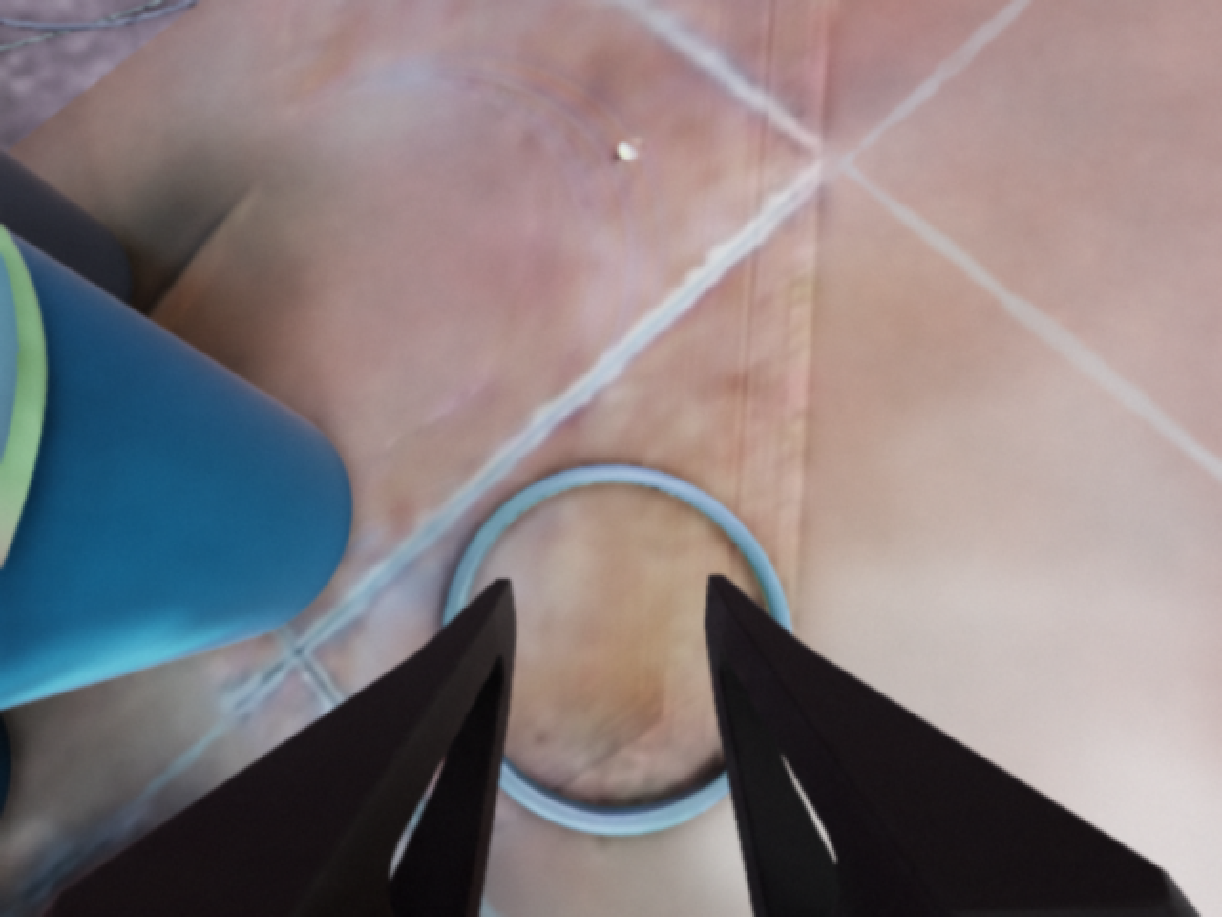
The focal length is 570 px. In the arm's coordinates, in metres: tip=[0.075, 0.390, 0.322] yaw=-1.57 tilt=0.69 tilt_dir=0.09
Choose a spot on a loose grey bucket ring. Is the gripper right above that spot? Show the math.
Loose grey bucket ring: pixel (646, 478)
Spot straight below the gripper: (644, 579)
Offset right in the image ≈ 0.004 m
Offset up in the image ≈ 0.077 m
Image right, in the arm's axes = (cos(yaw), sin(yaw)) = (cos(-1.57), sin(-1.57)) = (0.001, -1.000)
Image up, in the arm's axes = (-sin(yaw), cos(yaw)) = (1.000, 0.001)
Move = offset right × image right + offset up × image up = 0.004 × (0.001, -1.000) + 0.077 × (1.000, 0.001) = (0.077, -0.004) m
New position = tip + move = (0.075, 0.390) + (0.077, -0.004) = (0.152, 0.386) m
Length of the move = √(0.077² + (-0.004)²) = 0.077 m
Lined up (within 0.02 m)? 0.077 ≥ 0.02, so no
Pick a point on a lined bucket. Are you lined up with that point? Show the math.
Lined bucket: pixel (201, 522)
Spot straight below the gripper: (644, 579)
Offset right in the image ≈ -0.223 m
Offset up in the image ≈ 0.036 m
Image right, in the arm's axes = (cos(yaw), sin(yaw)) = (cos(-1.57), sin(-1.57)) = (0.001, -1.000)
Image up, in the arm's axes = (-sin(yaw), cos(yaw)) = (1.000, 0.001)
Move = offset right × image right + offset up × image up = -0.223 × (0.001, -1.000) + 0.036 × (1.000, 0.001) = (0.036, 0.223) m
New position = tip + move = (0.075, 0.390) + (0.036, 0.223) = (0.111, 0.613) m
Length of the move = √(0.036² + 0.223²) = 0.226 m
Lined up (within 0.02 m)? 0.226 ≥ 0.02, so no
